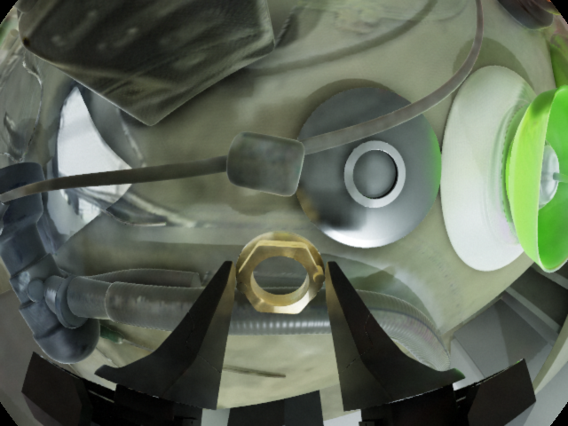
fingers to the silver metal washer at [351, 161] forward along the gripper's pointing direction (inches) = 2
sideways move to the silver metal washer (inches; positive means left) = -2
